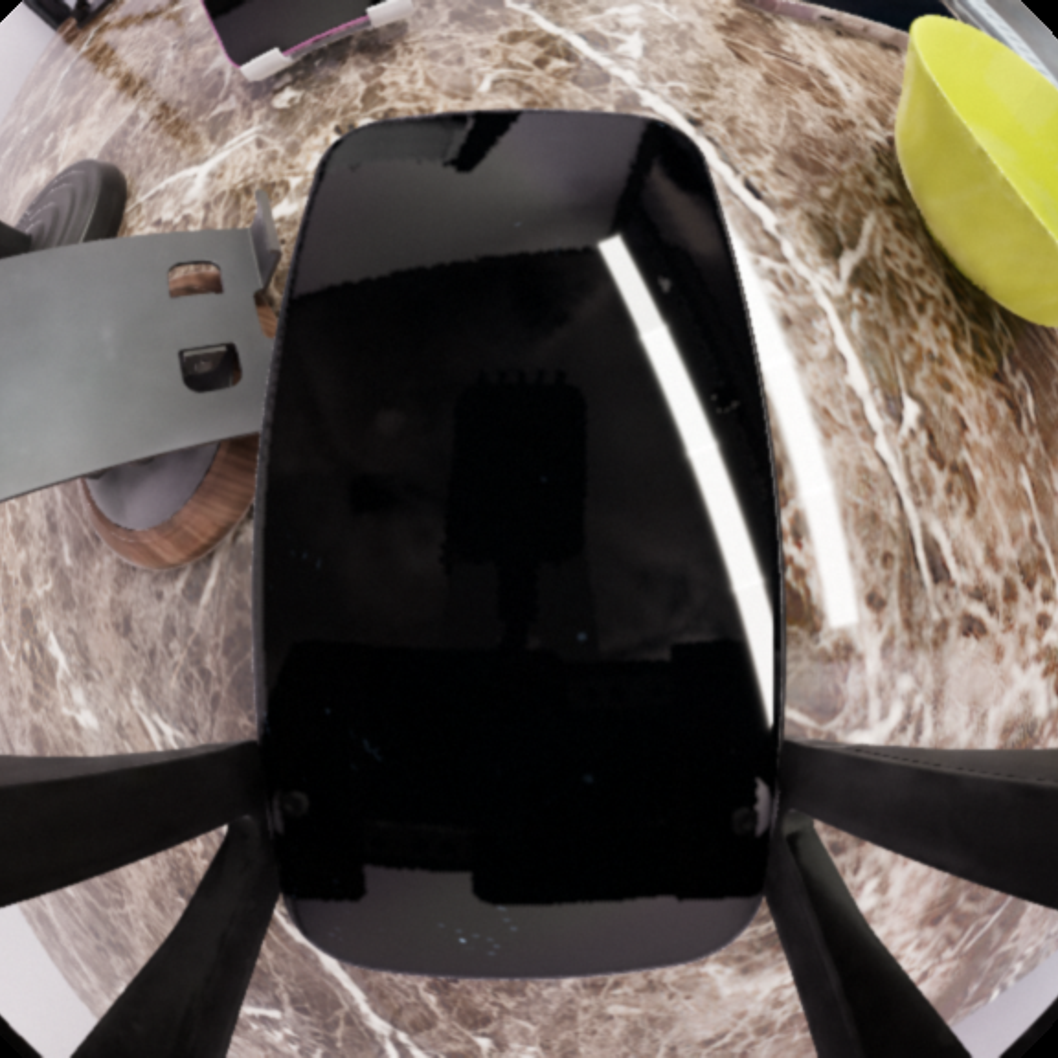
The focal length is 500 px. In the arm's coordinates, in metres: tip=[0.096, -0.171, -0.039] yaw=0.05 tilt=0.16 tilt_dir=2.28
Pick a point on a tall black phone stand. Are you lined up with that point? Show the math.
Tall black phone stand: pixel (52, 213)
Spot straight below the gripper: (542, 696)
Gap right in the picture ≈ -0.211 m
Gap up in the picture ≈ 0.180 m
Picture right, in the arm's axes = (cos(yaw), sin(yaw)) = (cos(0.05), sin(0.05)) = (0.999, 0.050)
Picture up, in the arm's axes = (-sin(yaw), cos(yaw)) = (-0.050, 0.999)
Move = gap right * picture right + gap up * picture up = -0.211 * (0.999, 0.050) + 0.180 * (-0.050, 0.999) = (-0.220, 0.169) m
New position = tip + move = (0.096, -0.171) + (-0.220, 0.169) = (-0.124, -0.002) m
Distance to move = sqrt((-0.220)^2 + 0.169^2) = 0.277 m
Lined up (within 0.02 m)? 0.277 >= 0.02, so no
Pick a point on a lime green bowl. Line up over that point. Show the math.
Lime green bowl: pixel (972, 212)
Spot straight below the gripper: (542, 696)
Gap right in the picture ≈ 0.114 m
Gap up in the picture ≈ 0.120 m
Picture right, in the arm's axes = (cos(yaw), sin(yaw)) = (cos(0.05), sin(0.05)) = (0.999, 0.050)
Picture up, in the arm's axes = (-sin(yaw), cos(yaw)) = (-0.050, 0.999)
Move = gap right * picture right + gap up * picture up = 0.114 * (0.999, 0.050) + 0.120 * (-0.050, 0.999) = (0.108, 0.126) m
New position = tip + move = (0.096, -0.171) + (0.108, 0.126) = (0.204, -0.045) m
Distance to move = sqrt(0.108^2 + 0.126^2) = 0.166 m
Lined up to begin with (within 0.02 m)? 0.166 >= 0.02, so no
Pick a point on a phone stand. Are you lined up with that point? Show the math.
Phone stand: pixel (388, 15)
Spot straight below the gripper: (542, 696)
Gap right in the picture ≈ -0.052 m
Gap up in the picture ≈ 0.224 m
Picture right, in the arm's axes = (cos(yaw), sin(yaw)) = (cos(0.05), sin(0.05)) = (0.999, 0.050)
Picture up, in the arm's axes = (-sin(yaw), cos(yaw)) = (-0.050, 0.999)
Move = gap right * picture right + gap up * picture up = -0.052 * (0.999, 0.050) + 0.224 * (-0.050, 0.999) = (-0.063, 0.221) m
New position = tip + move = (0.096, -0.171) + (-0.063, 0.221) = (0.033, 0.050) m
Distance to move = sqrt((-0.063)^2 + 0.221^2) = 0.230 m
Lined up (within 0.02 m)? 0.230 >= 0.02, so no
